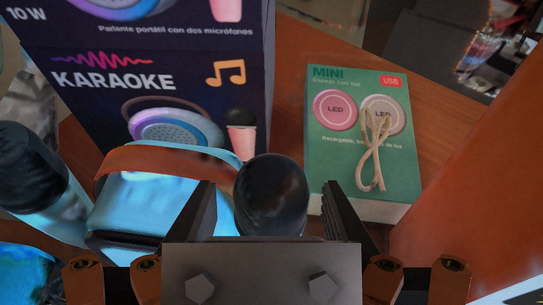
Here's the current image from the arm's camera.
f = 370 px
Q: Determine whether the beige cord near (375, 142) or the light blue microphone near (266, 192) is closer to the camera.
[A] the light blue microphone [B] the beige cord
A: A
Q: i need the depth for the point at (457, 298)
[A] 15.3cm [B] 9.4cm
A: B
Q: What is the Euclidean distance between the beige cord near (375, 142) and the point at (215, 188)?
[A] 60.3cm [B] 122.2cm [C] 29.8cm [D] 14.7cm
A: D
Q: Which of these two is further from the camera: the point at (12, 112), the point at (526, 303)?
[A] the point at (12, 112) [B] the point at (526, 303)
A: A
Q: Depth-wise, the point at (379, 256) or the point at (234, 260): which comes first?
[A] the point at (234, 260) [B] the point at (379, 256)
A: A
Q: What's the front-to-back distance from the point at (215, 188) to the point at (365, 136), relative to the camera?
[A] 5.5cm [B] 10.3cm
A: B
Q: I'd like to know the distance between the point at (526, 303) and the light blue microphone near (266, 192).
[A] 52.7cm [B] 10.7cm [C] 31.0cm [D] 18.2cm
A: B
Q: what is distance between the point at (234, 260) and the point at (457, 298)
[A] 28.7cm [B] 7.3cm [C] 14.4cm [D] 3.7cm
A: B
